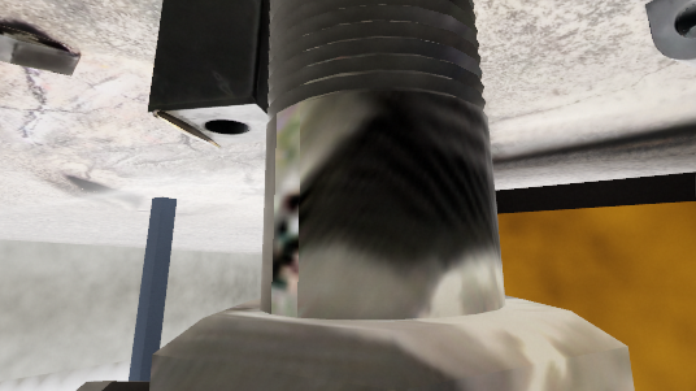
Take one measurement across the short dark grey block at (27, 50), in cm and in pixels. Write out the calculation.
Actual size ≈ 7.0 cm
Opposite edges: (23, 66), (33, 33)
Size in the image = sqrt((33 - 23)^2 + (66 - 33)^2) = 34 px
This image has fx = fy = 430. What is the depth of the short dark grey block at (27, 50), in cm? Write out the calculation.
Depth = focal length * actual size / size in the image = 430 * 7.0 / 34 = 88.5 cm
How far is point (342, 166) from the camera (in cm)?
6.8
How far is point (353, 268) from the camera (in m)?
0.06
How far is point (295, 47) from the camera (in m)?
0.08
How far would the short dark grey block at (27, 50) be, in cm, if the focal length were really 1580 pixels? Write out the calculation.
Depth = focal length * actual size / size in the image = 1580 * 7.0 / 34 = 325.3 cm
